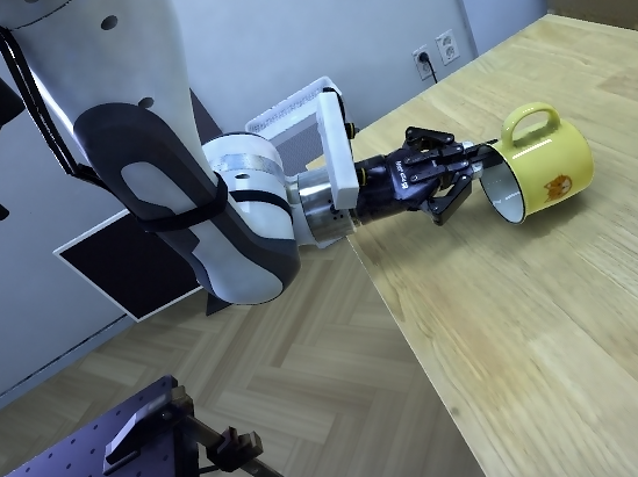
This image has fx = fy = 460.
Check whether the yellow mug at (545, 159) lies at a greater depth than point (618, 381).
Yes.
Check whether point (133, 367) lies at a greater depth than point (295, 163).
Yes.
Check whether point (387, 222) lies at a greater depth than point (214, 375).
No.
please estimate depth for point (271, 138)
1.50 meters.
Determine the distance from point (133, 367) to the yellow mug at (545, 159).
1.83 meters.
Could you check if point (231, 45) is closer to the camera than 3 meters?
Yes.
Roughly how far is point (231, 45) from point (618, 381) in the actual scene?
1.58 meters.
